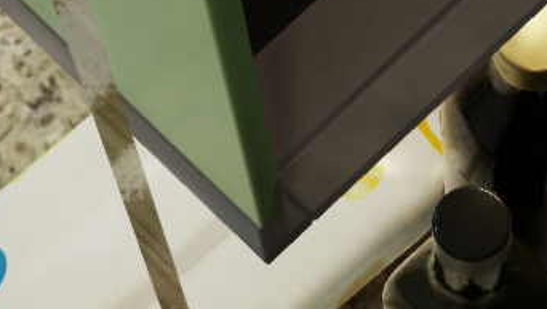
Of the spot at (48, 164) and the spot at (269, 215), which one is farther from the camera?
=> the spot at (48, 164)
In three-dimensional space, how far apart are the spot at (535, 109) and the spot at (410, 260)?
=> 8 centimetres
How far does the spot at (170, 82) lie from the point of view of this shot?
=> 78 centimetres
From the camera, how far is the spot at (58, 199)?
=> 143 centimetres
